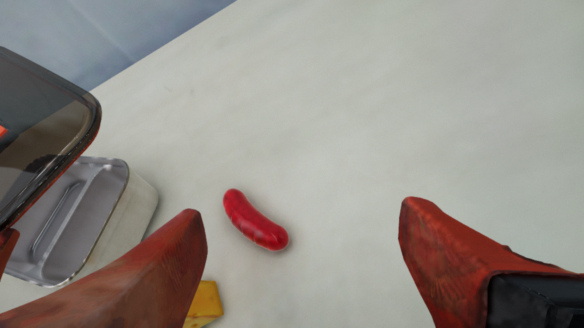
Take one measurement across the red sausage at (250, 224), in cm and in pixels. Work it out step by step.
Actual size ≈ 2.8 cm
Edges: (242, 234), (261, 213)
Size in pixels = √((261 - 242)² + (234 - 213)²) = 28 px
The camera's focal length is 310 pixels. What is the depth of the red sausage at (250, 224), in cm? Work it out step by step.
Distance = focal length · actual size / size in pixels = 310 · 2.8 / 28 = 31.0 cm
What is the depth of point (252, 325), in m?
0.277
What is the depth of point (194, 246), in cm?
11.1
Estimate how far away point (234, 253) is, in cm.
32.0
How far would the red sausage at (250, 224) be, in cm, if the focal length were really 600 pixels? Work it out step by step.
Distance = focal length · actual size / size in pixels = 600 · 2.8 / 28 = 60.0 cm
